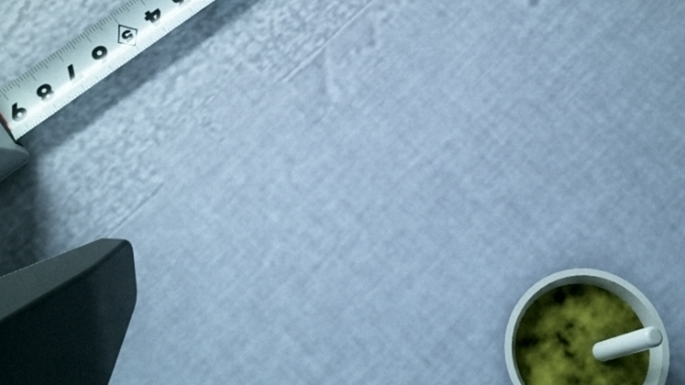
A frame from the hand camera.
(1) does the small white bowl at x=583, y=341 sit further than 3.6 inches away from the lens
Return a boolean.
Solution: True
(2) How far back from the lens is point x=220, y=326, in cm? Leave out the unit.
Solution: 21.7
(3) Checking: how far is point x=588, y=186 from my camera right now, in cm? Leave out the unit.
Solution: 22.1
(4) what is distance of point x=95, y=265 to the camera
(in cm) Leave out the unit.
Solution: 9.7
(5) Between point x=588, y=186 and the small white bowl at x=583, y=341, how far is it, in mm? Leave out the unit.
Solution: 50
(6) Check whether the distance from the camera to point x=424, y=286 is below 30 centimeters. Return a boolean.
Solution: True
